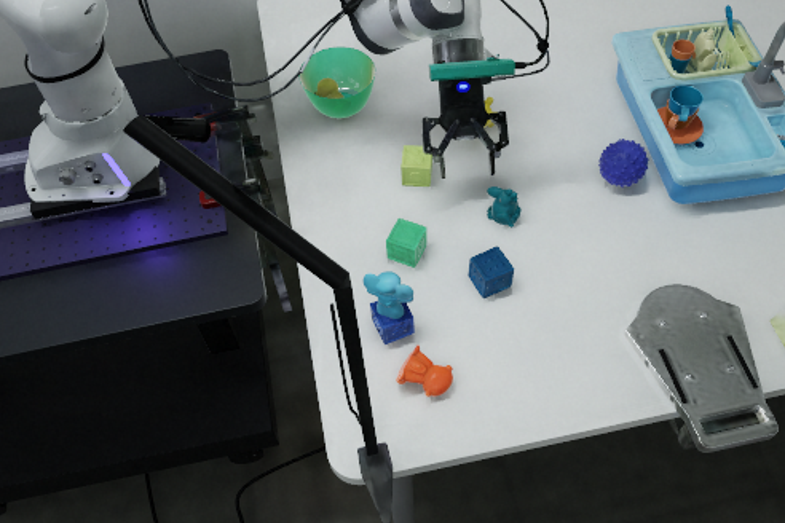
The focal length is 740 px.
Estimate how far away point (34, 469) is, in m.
1.588
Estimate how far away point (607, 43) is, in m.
1.593
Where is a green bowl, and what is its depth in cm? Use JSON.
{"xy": [340, 64], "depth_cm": 151.4}
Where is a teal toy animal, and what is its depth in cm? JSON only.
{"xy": [506, 198], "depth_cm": 129.1}
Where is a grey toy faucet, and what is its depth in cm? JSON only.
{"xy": [761, 86], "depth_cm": 134.0}
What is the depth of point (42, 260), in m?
1.174
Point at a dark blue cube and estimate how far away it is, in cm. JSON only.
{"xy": [482, 273], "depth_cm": 121.3}
